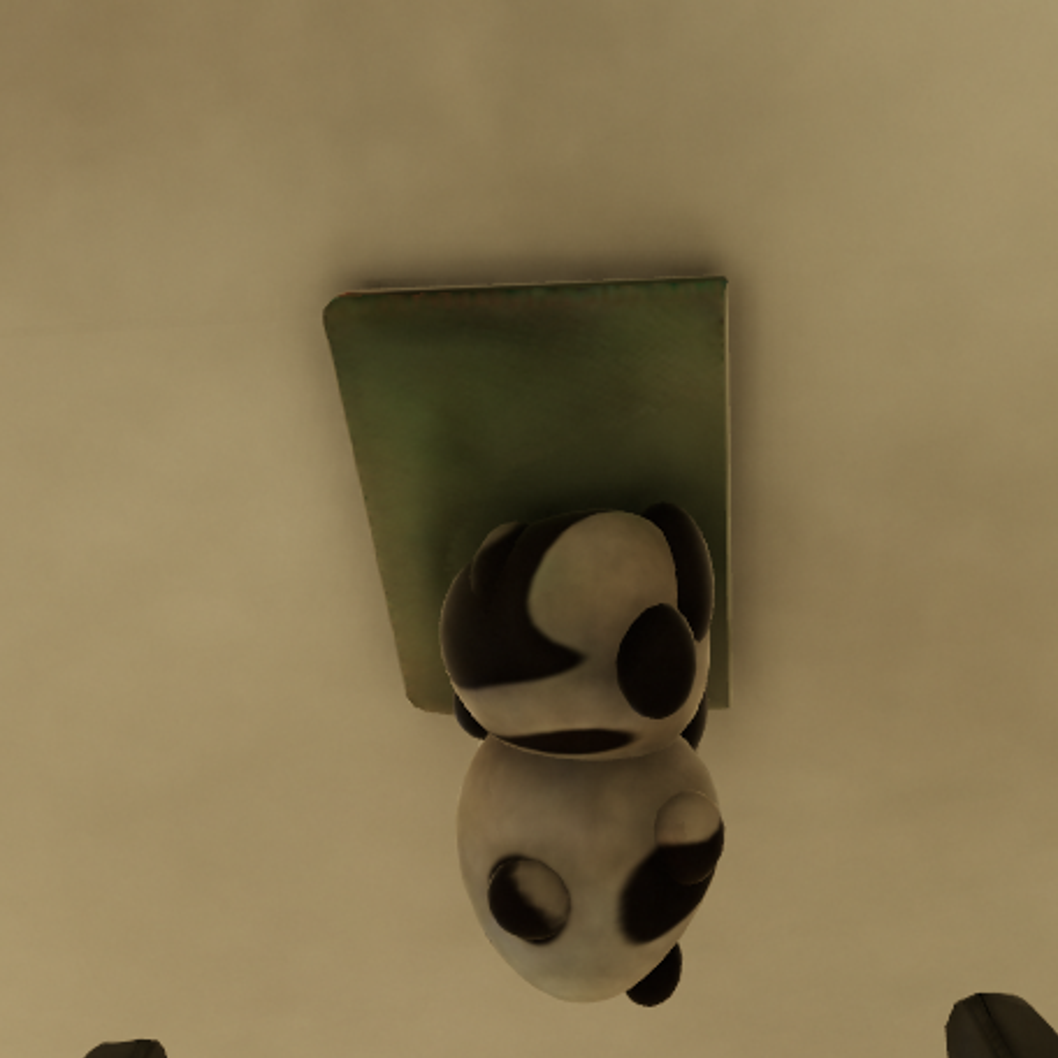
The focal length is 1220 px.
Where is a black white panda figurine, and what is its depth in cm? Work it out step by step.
Pixel: (622, 655)
Edge pixels: (572, 510), (595, 1001)
Size in pixels = √((595 − 572)² + (1001 − 510)²) = 492 px
Physical size ≈ 5.4 cm
Distance = focal length × physical size / size in pixels = 1220 × 5.4 / 492 = 13.4 cm
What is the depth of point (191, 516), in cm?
15.5
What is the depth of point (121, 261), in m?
0.133
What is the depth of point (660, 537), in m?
0.137
